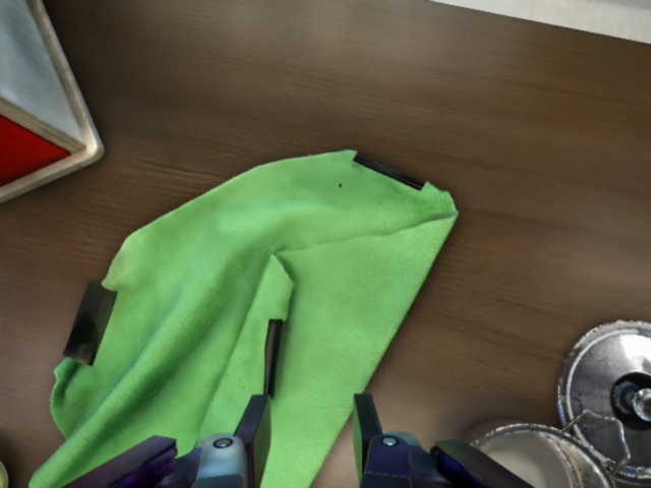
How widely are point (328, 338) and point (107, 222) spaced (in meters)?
0.167

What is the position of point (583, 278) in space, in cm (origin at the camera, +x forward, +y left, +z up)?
(24.6, -17.0, -2.2)

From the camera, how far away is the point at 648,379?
23.4cm

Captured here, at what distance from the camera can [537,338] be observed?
0.241 m

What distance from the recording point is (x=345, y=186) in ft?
0.829

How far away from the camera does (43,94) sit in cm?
22.3

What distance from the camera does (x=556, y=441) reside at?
22.8cm

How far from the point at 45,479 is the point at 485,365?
0.264 metres

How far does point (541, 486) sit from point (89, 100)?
39.2 centimetres

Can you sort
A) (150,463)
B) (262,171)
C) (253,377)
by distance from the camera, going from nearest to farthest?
(150,463)
(253,377)
(262,171)

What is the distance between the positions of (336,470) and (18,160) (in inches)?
10.78

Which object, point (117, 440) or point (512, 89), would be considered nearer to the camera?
point (117, 440)

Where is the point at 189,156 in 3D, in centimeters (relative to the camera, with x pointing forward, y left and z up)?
(25.7, 9.4, 6.1)

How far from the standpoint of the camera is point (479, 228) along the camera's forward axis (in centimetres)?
25.0

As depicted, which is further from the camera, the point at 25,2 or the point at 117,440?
the point at 25,2

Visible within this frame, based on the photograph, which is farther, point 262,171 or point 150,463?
point 262,171

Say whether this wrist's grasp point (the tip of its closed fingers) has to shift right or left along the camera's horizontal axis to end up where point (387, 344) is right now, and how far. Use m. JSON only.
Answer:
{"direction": "right", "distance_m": 0.044}

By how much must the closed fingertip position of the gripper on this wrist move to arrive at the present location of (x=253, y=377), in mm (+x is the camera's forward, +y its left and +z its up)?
(70, 38, -8)

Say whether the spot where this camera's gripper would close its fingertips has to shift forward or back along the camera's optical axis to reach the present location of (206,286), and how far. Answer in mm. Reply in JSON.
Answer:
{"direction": "forward", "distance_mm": 74}

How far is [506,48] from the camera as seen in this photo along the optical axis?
10.50 inches

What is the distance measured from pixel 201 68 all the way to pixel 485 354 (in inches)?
10.82

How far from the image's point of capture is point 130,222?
9.91 inches

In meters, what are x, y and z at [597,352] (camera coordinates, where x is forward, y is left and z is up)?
(0.239, -0.174, -0.069)

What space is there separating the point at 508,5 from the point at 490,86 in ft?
3.423

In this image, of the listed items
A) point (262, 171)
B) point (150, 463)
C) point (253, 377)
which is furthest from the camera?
point (262, 171)

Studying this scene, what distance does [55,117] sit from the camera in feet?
0.737

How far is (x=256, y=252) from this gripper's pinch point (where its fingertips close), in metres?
0.119
